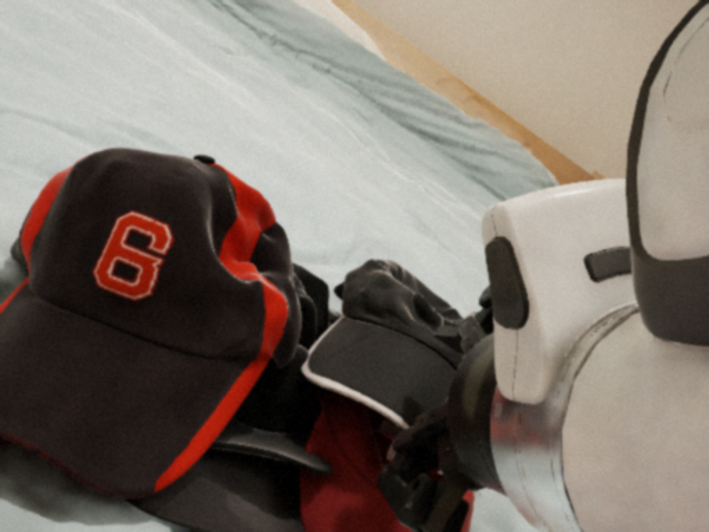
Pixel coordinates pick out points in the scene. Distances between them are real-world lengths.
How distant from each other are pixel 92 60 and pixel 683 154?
82.1 cm

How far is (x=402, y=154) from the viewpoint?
1577 mm

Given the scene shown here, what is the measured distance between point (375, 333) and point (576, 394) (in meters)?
0.292

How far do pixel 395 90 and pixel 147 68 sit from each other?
810 millimetres

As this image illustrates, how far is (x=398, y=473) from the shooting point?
0.354 m

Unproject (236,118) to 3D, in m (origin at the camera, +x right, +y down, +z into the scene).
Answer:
(-0.172, -0.214, 1.000)

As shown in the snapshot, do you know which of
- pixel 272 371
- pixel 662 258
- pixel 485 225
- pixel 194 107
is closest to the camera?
pixel 662 258

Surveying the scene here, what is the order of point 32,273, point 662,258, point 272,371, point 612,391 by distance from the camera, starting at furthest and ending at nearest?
point 272,371 > point 32,273 > point 612,391 > point 662,258

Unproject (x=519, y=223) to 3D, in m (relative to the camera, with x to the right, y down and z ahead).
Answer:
(0.054, -0.014, 0.226)

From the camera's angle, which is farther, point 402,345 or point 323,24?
point 323,24

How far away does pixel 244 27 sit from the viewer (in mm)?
1504

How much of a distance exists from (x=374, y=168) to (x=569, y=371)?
3.583 feet

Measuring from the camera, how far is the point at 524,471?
220 millimetres

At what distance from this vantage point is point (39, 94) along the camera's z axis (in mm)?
694

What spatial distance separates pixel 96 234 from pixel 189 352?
0.265 feet

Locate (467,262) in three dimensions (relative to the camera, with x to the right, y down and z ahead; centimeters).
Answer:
(18.5, -0.6, 113.3)

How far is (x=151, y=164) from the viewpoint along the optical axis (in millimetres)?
399

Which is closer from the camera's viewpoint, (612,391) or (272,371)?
(612,391)

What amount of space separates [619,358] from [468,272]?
84.7 cm

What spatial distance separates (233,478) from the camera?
40.8 cm

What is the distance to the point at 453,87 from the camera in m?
2.129

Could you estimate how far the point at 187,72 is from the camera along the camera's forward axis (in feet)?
3.364

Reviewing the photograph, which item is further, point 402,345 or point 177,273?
point 402,345
